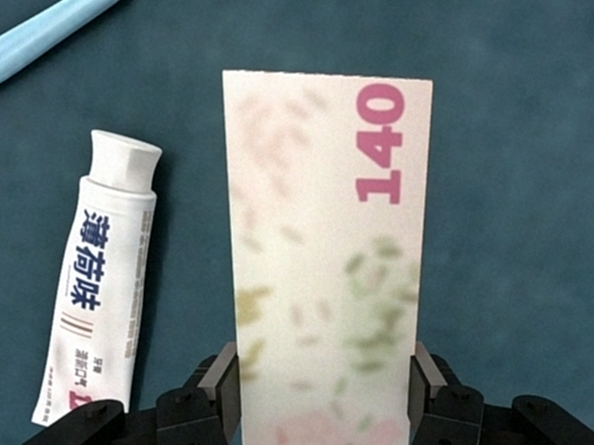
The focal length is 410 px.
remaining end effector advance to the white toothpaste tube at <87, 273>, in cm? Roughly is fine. 7 centimetres
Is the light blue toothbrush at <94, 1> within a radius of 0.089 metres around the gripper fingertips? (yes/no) No
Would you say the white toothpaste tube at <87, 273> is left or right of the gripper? Left
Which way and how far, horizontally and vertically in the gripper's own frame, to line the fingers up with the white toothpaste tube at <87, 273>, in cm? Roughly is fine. 12 centimetres to the left; 2 centimetres up
